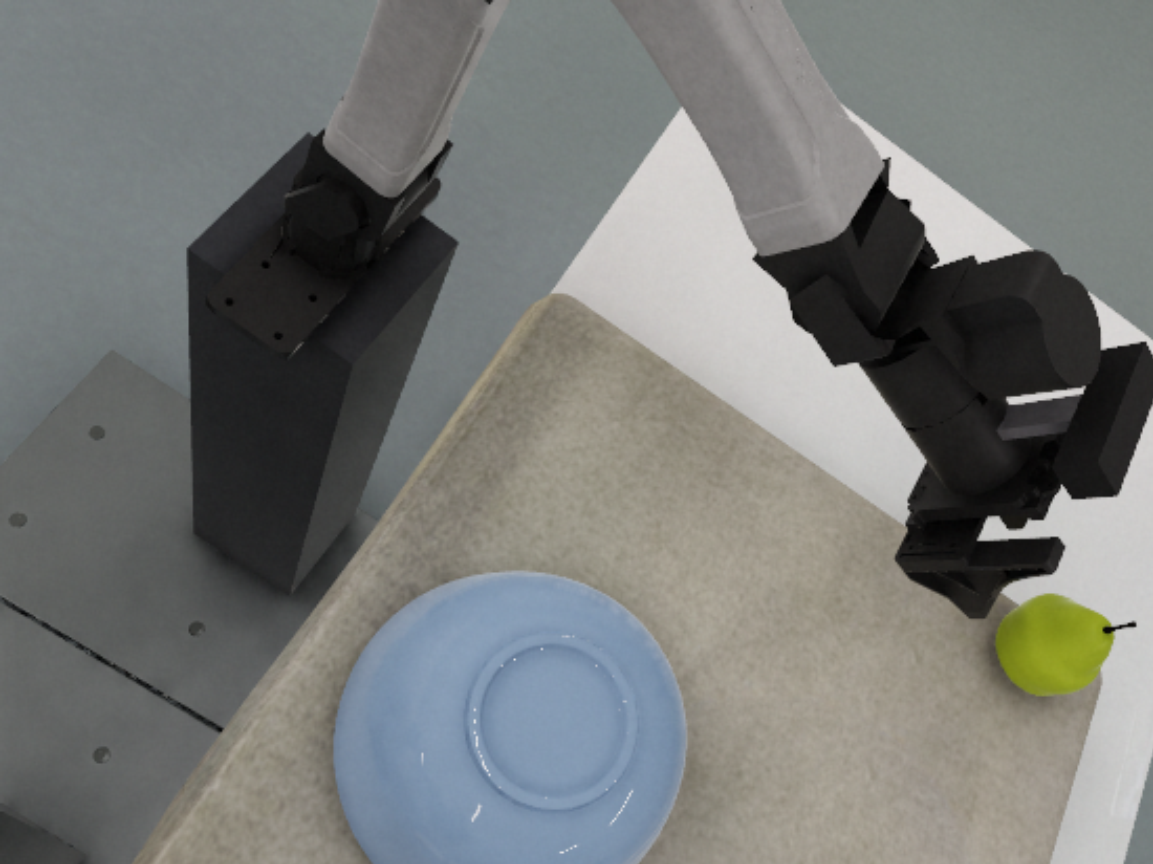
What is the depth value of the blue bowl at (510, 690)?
Roughly 56.1 cm.
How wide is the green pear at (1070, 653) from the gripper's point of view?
Roughly 7.2 cm.
